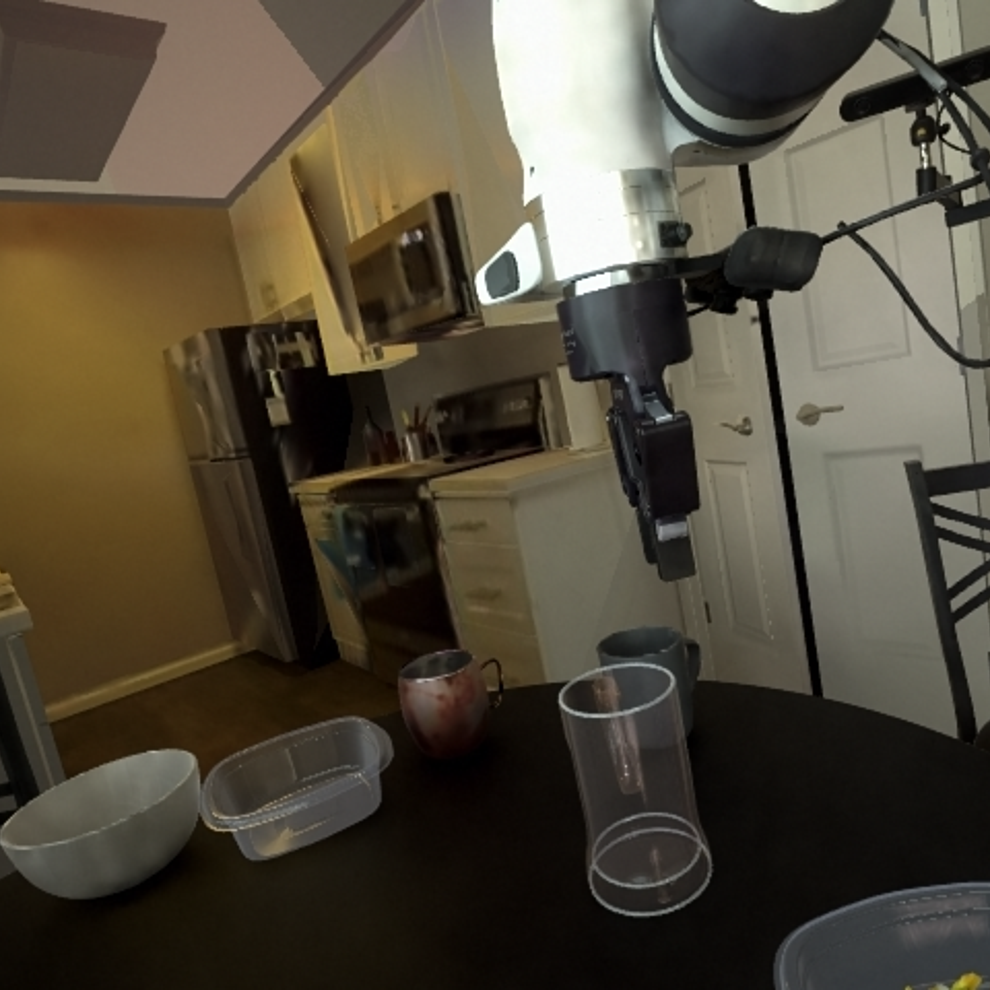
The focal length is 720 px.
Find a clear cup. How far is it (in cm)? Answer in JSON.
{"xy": [658, 807], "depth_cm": 50.4}
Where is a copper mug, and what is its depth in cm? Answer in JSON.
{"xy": [448, 698], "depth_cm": 76.8}
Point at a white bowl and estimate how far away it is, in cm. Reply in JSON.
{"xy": [122, 801], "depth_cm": 74.8}
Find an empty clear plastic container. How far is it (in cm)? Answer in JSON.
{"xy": [328, 768], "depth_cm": 80.5}
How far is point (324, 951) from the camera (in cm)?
53.5
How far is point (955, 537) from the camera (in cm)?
132.6
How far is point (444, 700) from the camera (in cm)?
76.7
